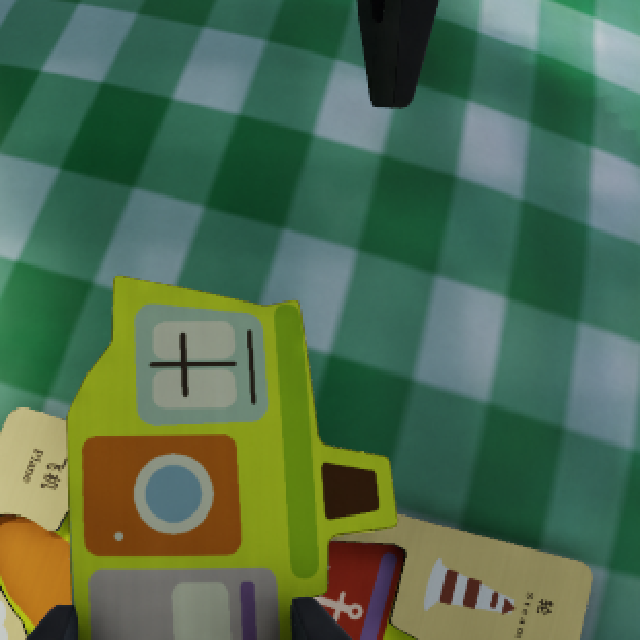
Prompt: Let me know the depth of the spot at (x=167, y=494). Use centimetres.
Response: 10.4 cm

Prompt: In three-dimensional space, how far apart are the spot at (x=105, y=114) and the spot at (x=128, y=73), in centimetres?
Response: 2.0 cm

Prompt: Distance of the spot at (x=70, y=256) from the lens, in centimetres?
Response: 23.0 cm

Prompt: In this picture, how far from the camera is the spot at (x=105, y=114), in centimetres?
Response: 25.2 cm

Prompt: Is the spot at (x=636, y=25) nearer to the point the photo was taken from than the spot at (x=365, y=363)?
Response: No

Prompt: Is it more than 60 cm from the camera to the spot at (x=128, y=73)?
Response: No

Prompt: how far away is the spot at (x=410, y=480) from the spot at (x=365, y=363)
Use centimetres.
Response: 3.7 cm

